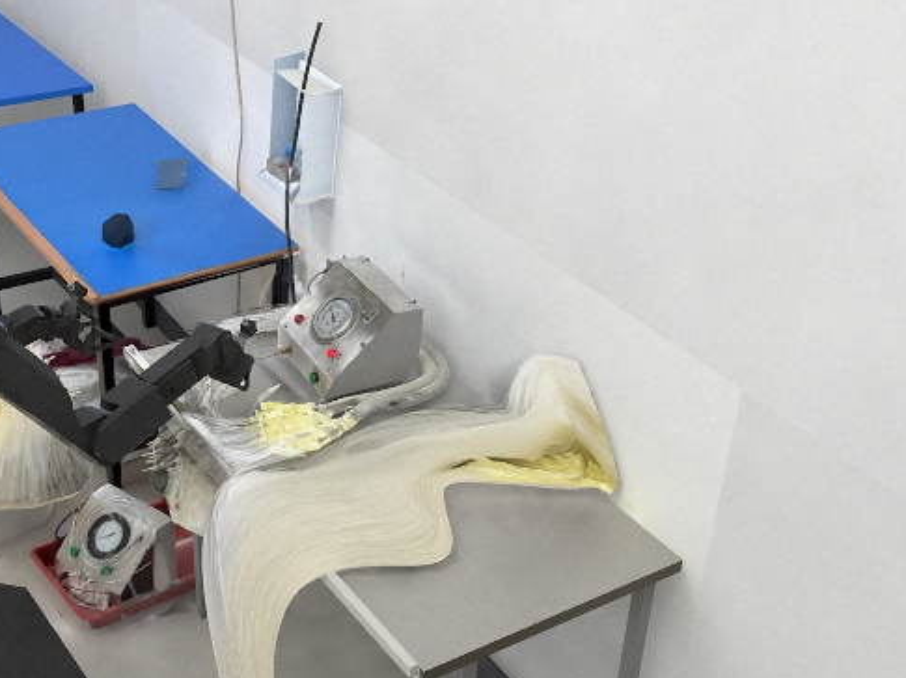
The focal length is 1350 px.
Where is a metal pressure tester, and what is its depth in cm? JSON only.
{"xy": [379, 334], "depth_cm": 288.5}
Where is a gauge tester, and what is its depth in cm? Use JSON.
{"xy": [107, 526], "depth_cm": 354.9}
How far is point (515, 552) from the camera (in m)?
2.516
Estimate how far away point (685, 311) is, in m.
2.343
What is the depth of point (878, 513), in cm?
207.3
